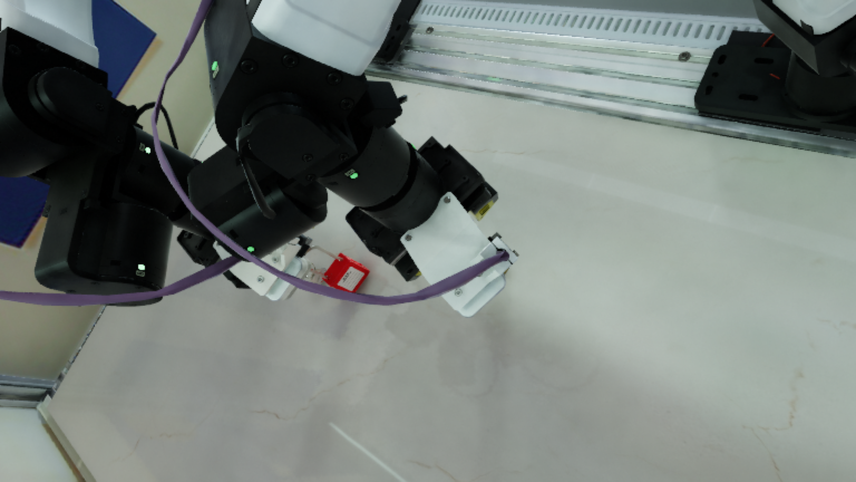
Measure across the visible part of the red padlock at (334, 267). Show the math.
True size ~ 3.9 cm
Endpoints: (326, 282), (342, 253)
Size in the image = sqrt((342 - 326)**2 + (282 - 253)**2) = 33 px
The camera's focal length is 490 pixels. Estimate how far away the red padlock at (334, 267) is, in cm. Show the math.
Distance from the camera = focal length * true size / size in the image = 490 * 3.9 / 33 = 57.9 cm
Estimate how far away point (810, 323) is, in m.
0.40
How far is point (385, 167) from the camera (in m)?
0.30
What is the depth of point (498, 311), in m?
0.52
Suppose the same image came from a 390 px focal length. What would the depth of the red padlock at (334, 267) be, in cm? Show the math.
Distance from the camera = focal length * true size / size in the image = 390 * 3.9 / 33 = 46.1 cm
